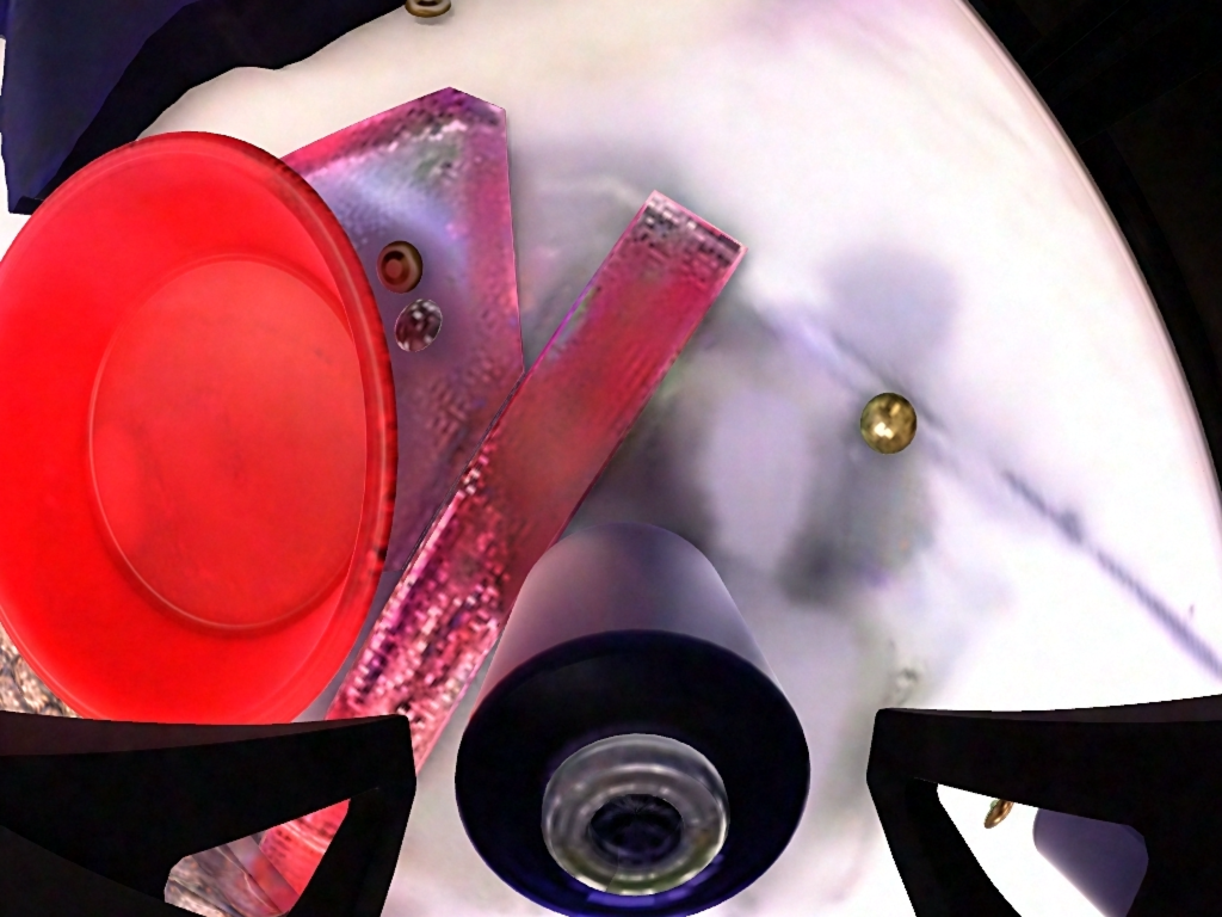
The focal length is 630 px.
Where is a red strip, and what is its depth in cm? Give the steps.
Position in the image: (594, 386)
Edges: (478, 447), (577, 509)
Apparent size = √((577 − 478)² + (509 − 447)²) = 117 px
Real size ≈ 3.1 cm
Depth = focal length × real size / apparent size = 630 × 3.1 / 117 = 16.7 cm
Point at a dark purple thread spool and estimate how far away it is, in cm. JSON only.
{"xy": [670, 768], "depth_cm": 7.4}
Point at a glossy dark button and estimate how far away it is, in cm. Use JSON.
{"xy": [427, 318], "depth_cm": 15.6}
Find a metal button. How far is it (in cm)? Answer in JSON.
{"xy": [878, 424], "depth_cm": 16.1}
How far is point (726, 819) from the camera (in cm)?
7.5
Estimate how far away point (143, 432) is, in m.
0.16
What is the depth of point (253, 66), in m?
0.16
